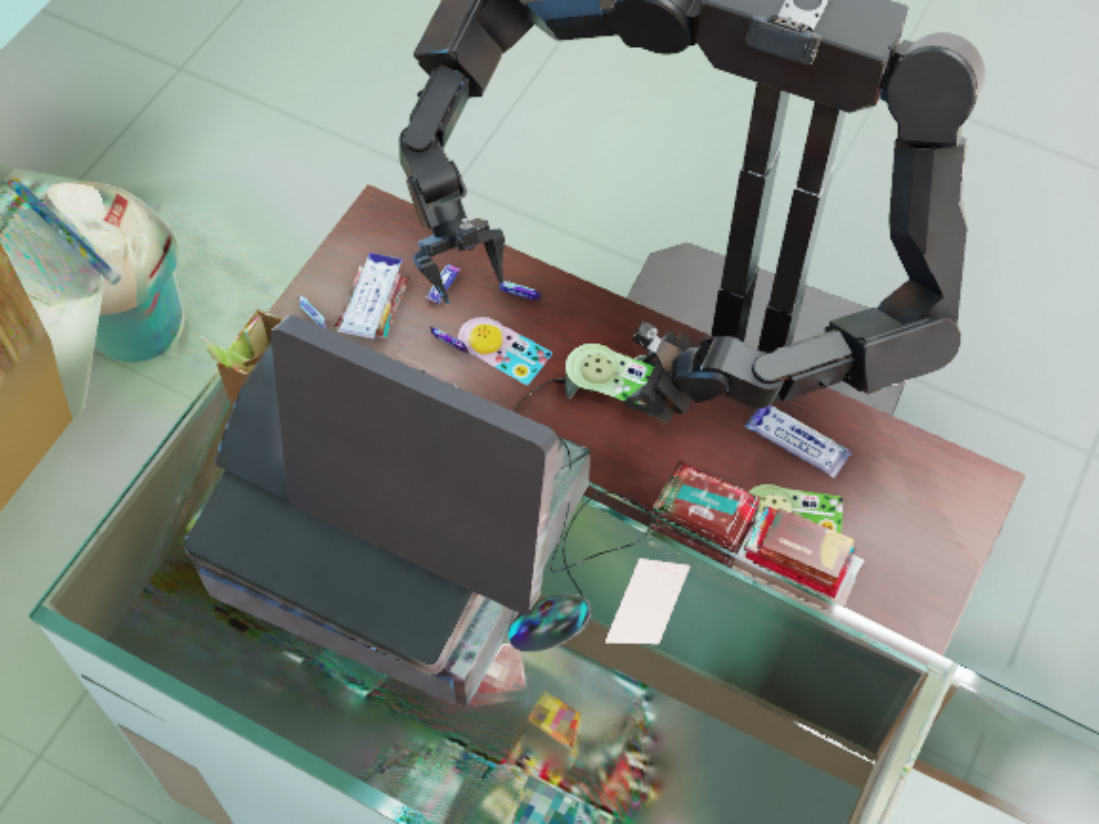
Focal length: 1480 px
Query: How far does the white card located at (661, 585) lie from the point of view of this shot? Round it.
Result: Around 2.1 metres
Query: Compare the cash register located at (465, 498) with the bucket located at (141, 234): which one is closer to the camera?
Result: The cash register
